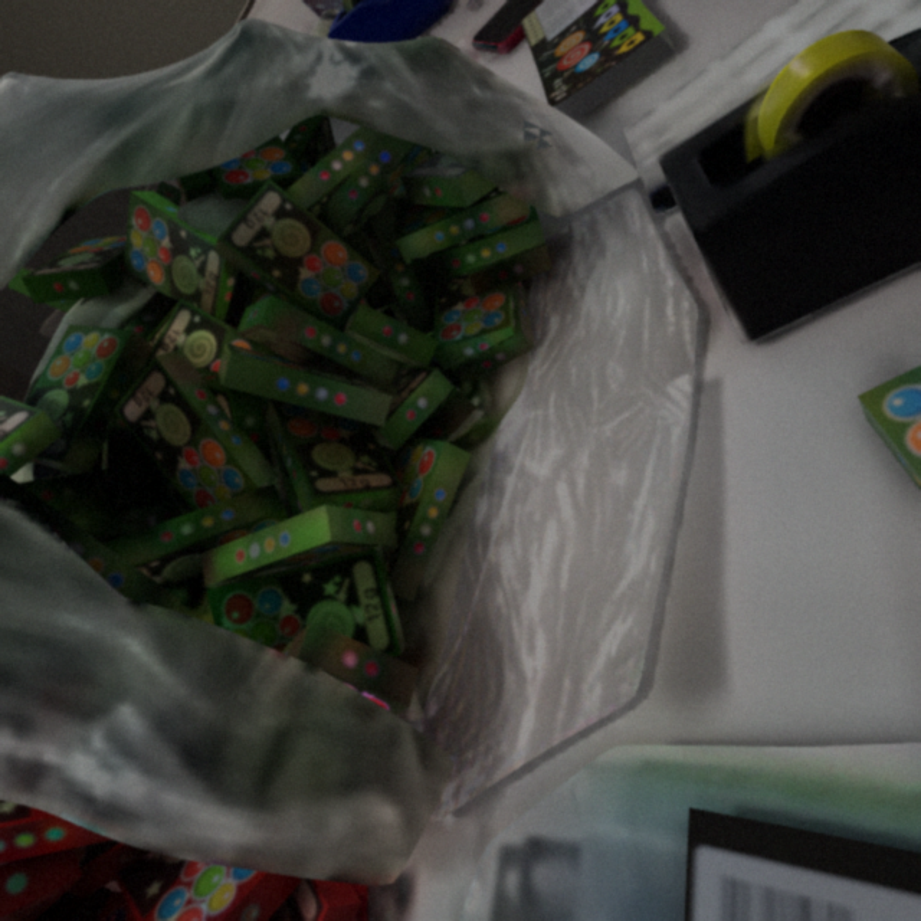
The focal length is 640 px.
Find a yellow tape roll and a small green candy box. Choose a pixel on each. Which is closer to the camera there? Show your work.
Yellow tape roll: at (841, 49), depth ~ 21.2 cm
Small green candy box: at (287, 383), depth ~ 29.1 cm
Depths: 21.2 < 29.1
Answer: yellow tape roll
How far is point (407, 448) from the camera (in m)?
0.339
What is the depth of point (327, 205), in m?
0.364
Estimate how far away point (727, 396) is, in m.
0.267
